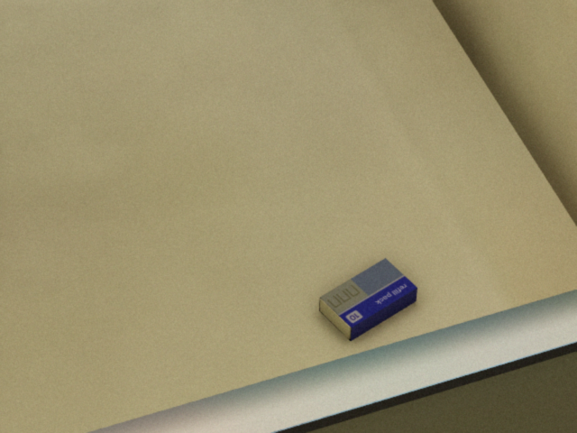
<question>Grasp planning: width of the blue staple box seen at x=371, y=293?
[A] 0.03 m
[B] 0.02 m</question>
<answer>[A]</answer>
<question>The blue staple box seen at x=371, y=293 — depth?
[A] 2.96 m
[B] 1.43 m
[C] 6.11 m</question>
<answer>[B]</answer>
